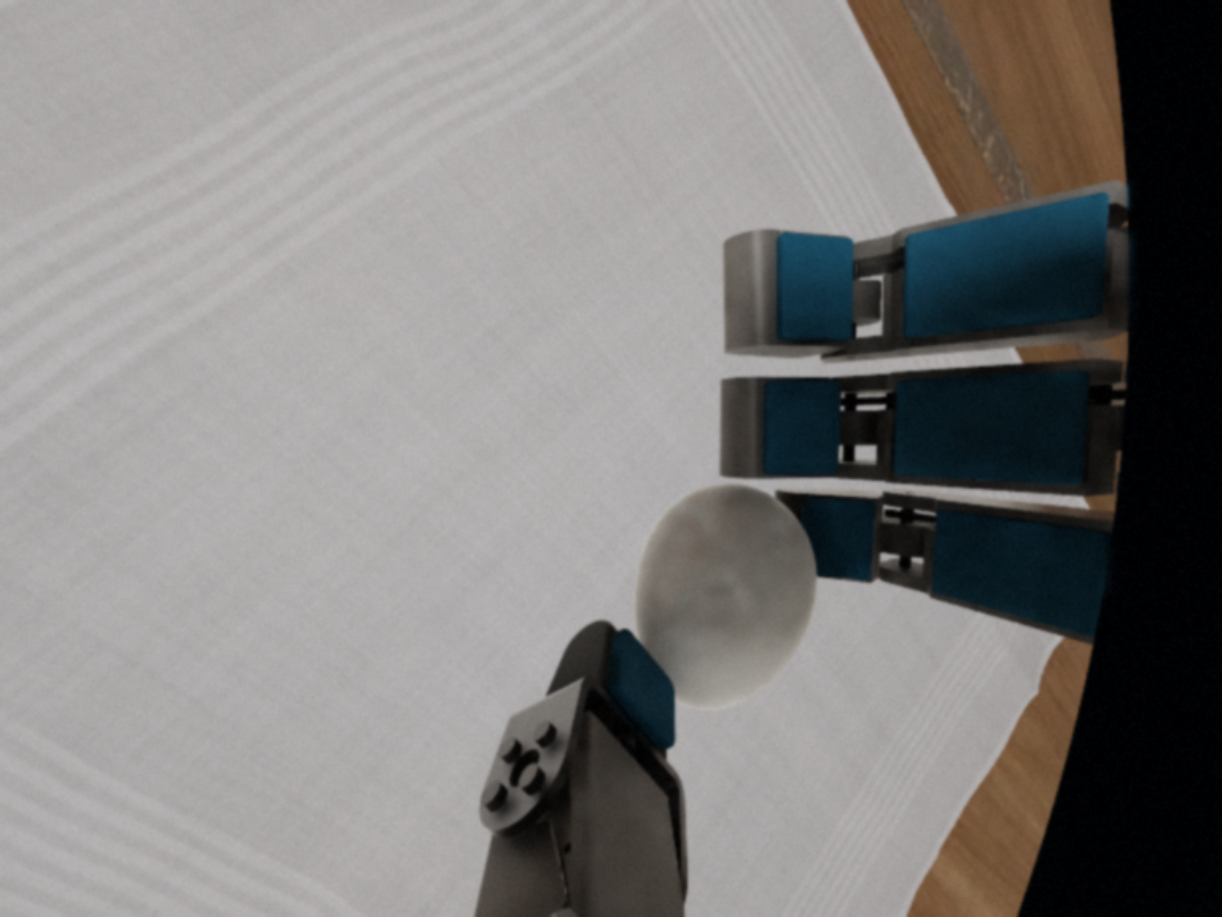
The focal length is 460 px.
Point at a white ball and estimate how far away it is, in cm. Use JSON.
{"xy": [731, 628], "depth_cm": 10.4}
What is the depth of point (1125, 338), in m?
0.26
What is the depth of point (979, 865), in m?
0.22
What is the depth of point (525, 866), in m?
0.07
